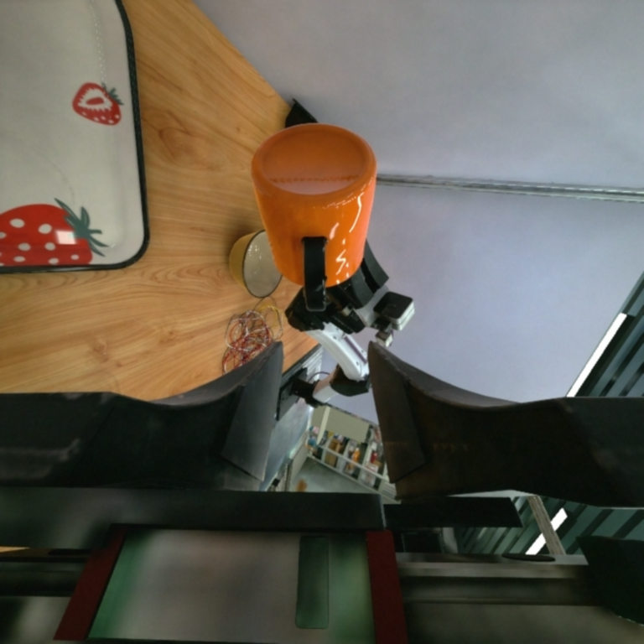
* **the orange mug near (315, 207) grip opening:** 76 mm
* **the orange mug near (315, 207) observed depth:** 134 mm
